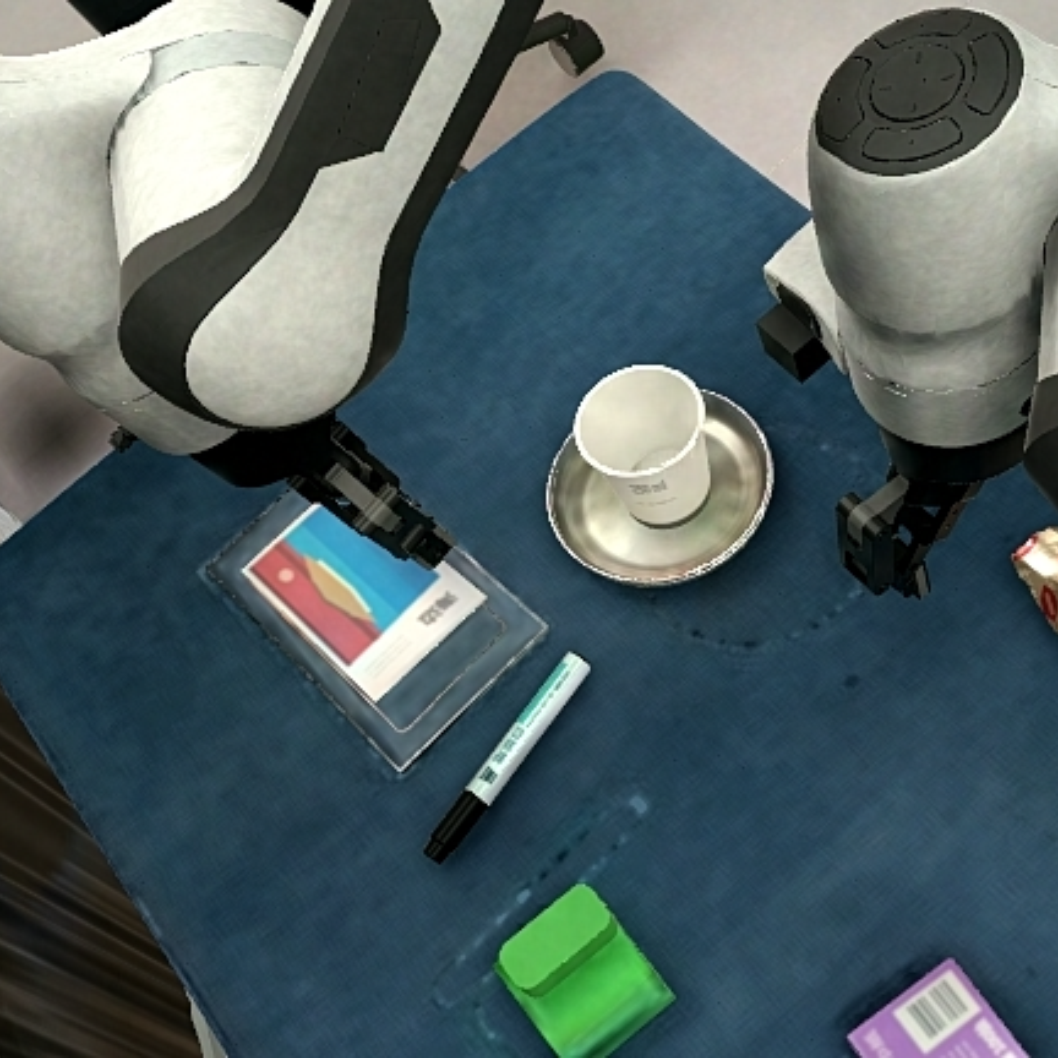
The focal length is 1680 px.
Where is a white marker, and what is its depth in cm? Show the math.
Position in the image: (569, 667)
Edge pixels: (478, 795), (582, 656)
Span in the image = √((582 − 478)² + (795 − 656)²) = 174 px
Actual span ≈ 9.8 cm
Distance = focal length × actual span ÷ span in the image = 1680 × 9.8 ÷ 174 = 94.6 cm
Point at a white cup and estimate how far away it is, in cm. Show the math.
Position in the image: (662, 449)
Edge pixels: (635, 364), (647, 526)
Span in the image = √((647 − 635)² + (526 − 364)²) = 162 px
Actual span ≈ 9.6 cm
Distance = focal length × actual span ÷ span in the image = 1680 × 9.6 ÷ 162 = 99.6 cm
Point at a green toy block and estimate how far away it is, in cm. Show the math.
Position in the image: (554, 953)
Edge pixels: (534, 918), (626, 1038)
Span in the image = √((626 − 534)² + (1038 − 918)²) = 151 px
Actual span ≈ 7.9 cm
Distance = focal length × actual span ÷ span in the image = 1680 × 7.9 ÷ 151 = 87.9 cm
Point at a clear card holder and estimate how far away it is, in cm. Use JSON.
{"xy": [437, 652], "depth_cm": 100.6}
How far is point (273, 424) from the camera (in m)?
0.604
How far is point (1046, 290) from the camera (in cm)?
58.4
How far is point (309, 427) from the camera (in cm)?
76.0
